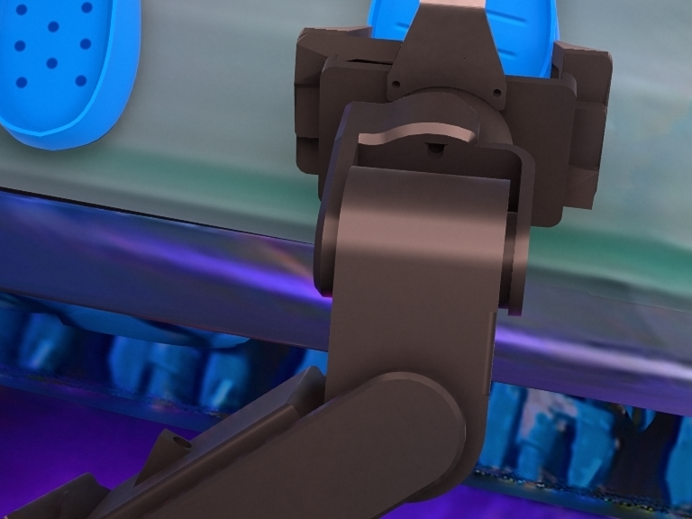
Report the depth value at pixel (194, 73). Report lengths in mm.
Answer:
Pixel (194, 73) sits about 724 mm away.
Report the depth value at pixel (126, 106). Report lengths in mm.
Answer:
Pixel (126, 106) sits about 724 mm away.
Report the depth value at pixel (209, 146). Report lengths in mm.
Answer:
Pixel (209, 146) sits about 717 mm away.
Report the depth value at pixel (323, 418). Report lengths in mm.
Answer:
Pixel (323, 418) sits about 506 mm away.
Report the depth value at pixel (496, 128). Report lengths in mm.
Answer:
Pixel (496, 128) sits about 576 mm away.
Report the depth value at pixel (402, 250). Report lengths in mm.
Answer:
Pixel (402, 250) sits about 505 mm away.
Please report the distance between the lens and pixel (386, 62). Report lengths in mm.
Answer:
The camera is 590 mm from pixel (386, 62).
